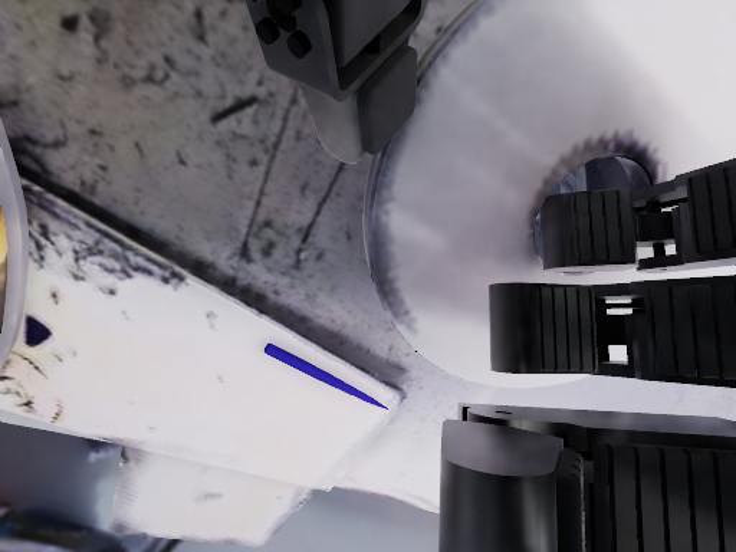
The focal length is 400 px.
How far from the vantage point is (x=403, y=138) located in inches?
4.19

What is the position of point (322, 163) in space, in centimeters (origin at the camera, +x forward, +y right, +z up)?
(18.4, -2.1, 5.3)

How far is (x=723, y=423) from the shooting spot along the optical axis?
7.1 centimetres

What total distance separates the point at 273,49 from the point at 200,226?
135mm

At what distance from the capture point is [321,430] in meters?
0.250

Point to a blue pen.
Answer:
(329, 377)

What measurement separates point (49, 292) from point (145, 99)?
102 mm

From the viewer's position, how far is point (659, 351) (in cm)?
9.3

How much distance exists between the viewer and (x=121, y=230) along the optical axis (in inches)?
7.40

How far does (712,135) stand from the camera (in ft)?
0.397

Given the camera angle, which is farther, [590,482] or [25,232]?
[25,232]

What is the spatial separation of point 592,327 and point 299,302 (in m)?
0.150

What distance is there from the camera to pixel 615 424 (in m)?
0.065

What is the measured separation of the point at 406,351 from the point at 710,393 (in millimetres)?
235

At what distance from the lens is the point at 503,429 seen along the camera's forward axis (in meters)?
0.062

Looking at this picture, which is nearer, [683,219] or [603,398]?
[683,219]

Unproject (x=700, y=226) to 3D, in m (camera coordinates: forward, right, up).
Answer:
(0.101, 0.085, 0.013)

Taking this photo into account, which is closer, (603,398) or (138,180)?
(138,180)
